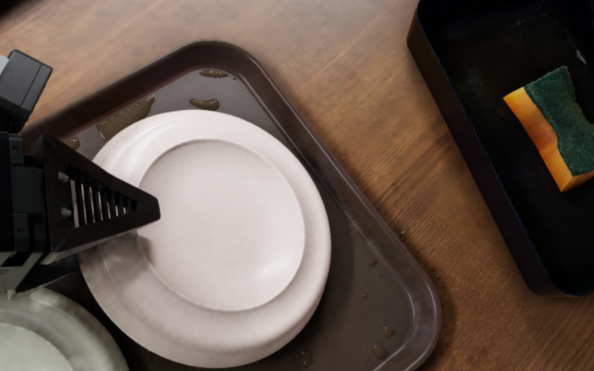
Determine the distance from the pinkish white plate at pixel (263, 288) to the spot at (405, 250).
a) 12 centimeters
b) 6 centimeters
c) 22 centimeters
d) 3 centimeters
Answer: a
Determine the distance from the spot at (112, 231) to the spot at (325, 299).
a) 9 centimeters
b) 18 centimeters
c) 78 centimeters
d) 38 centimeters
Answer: b
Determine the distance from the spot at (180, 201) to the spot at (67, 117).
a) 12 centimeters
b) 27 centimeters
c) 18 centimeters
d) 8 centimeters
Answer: a
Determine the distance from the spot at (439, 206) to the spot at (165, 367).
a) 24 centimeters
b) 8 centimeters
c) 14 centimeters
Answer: a
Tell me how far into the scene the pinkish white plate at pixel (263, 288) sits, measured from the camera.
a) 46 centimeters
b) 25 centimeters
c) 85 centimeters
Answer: a
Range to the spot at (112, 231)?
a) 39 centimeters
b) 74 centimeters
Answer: a
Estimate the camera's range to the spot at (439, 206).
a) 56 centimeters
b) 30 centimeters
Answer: a
